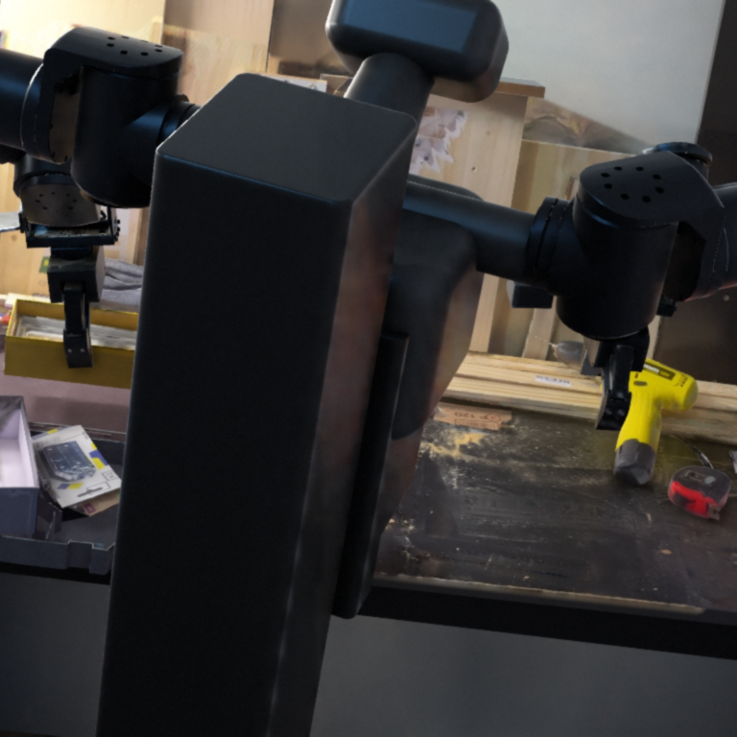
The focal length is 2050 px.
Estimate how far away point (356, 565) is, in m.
1.77
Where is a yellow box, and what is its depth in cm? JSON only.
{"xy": [46, 365], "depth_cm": 229.2}
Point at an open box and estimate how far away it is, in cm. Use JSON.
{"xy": [4, 425], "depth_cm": 224.2}
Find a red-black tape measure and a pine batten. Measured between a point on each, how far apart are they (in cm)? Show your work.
Red-black tape measure: pixel (693, 487), depth ≈ 233.0 cm
Pine batten: pixel (501, 394), depth ≈ 246.5 cm
Gap in the image plane ≈ 22.6 cm
Depth gap = 246.5 − 233.0 = 13.5 cm
Distance = √(gap in the image plane² + depth gap²) = √(22.6² + 13.5²) = 26.3 cm
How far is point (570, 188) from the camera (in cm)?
251.3
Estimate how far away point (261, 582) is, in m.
1.60
